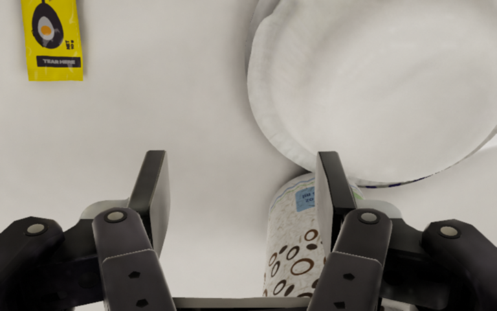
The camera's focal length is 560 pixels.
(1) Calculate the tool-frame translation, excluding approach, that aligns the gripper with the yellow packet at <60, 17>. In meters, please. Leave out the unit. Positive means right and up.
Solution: (-0.092, +0.024)
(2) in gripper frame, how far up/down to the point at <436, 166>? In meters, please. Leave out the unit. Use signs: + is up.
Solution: -0.045
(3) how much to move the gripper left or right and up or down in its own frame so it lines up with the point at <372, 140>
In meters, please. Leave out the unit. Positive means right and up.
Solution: (+0.063, -0.029)
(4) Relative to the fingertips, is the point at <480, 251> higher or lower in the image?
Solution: Lower.
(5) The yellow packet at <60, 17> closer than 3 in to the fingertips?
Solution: No.
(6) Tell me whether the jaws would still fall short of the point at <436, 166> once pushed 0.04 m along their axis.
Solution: Yes.
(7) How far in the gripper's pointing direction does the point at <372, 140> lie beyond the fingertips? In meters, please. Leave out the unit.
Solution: 0.084
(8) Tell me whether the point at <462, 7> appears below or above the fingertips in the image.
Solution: Above.
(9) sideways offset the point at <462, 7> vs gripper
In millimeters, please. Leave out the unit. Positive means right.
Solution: +94
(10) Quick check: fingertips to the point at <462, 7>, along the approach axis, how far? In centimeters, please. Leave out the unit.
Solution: 8.0
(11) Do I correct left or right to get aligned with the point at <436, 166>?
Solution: right
